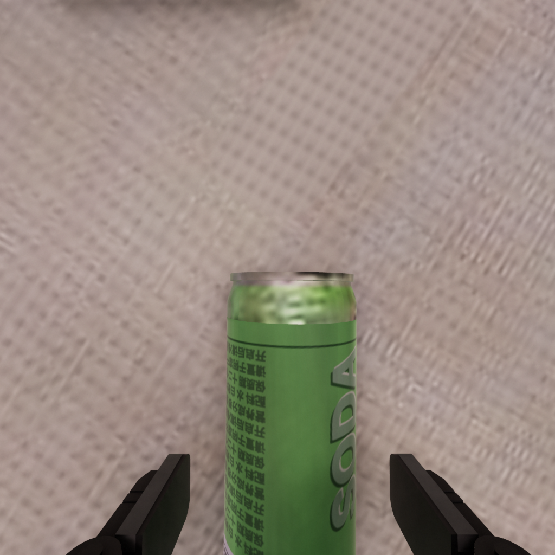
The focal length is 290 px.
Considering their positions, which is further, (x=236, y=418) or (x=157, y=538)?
(x=236, y=418)

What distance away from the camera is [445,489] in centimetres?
9.0

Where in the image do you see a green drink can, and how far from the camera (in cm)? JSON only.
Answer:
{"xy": [280, 501], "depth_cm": 9.6}

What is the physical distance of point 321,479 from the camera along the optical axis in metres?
0.098

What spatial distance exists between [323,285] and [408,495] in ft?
0.234

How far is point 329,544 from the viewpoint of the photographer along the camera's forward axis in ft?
0.324

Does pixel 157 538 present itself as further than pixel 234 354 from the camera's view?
No

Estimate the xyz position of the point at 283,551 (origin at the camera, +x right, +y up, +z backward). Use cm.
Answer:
(0.2, -9.1, -9.6)

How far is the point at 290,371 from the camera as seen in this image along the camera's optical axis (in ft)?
0.320

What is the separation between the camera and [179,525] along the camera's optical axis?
0.094 meters

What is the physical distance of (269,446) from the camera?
0.321ft

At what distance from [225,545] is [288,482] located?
46 millimetres

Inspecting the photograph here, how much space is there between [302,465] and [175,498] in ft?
0.137

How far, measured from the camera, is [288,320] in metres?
0.098

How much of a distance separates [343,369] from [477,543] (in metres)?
0.052

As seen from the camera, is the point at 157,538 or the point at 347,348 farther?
the point at 347,348

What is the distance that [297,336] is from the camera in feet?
0.321

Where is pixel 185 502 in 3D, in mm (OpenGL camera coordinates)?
(-32, -79, -101)
